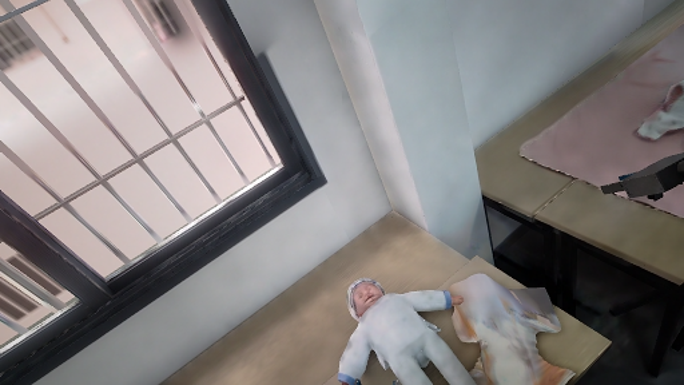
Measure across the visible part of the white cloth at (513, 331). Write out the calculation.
Real span ≈ 20.9 cm
Endpoints: (478, 342), (557, 318)
Span in pixels = √((557 - 478)² + (342 - 318)²) = 83 px
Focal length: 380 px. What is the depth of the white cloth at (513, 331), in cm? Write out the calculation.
Depth = focal length · real span / span in pixels = 380 · 20.9 / 83 = 95.7 cm
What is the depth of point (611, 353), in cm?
152.4
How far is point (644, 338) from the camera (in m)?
1.52
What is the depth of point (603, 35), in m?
1.73
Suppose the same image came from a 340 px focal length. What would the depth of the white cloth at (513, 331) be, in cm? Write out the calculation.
Depth = focal length · real span / span in pixels = 340 · 20.9 / 83 = 85.6 cm
